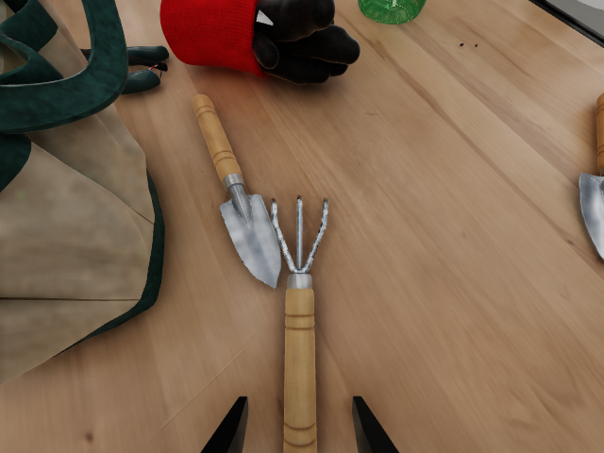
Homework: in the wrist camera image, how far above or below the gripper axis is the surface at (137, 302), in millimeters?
26 millimetres up.
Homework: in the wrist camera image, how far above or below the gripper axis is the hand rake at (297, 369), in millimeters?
3 millimetres up.
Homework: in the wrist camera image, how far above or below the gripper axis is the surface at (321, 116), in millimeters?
150 millimetres up.
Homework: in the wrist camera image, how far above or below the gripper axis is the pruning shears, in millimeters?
185 millimetres up.
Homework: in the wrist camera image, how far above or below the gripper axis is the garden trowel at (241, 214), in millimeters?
71 millimetres up.
